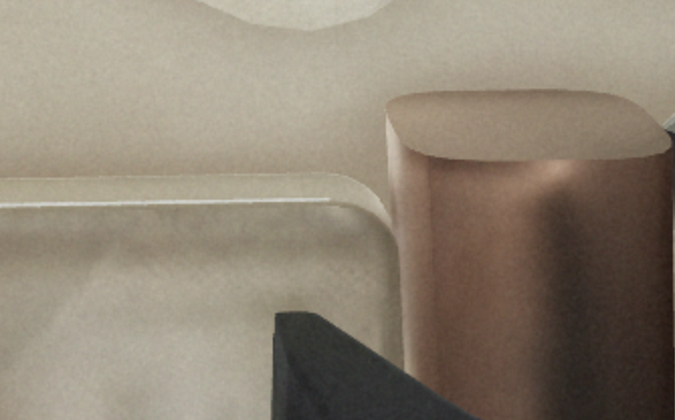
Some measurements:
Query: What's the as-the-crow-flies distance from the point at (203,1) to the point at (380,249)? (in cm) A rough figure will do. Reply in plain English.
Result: 2 cm
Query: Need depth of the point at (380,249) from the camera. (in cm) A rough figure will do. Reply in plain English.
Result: That's 13 cm.
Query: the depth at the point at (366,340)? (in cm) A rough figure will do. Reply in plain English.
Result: 14 cm or so.
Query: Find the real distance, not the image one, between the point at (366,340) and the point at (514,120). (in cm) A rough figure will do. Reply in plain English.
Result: Close to 2 cm.
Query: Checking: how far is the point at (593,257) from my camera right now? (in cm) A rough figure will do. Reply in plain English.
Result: The camera is 13 cm from the point at (593,257).
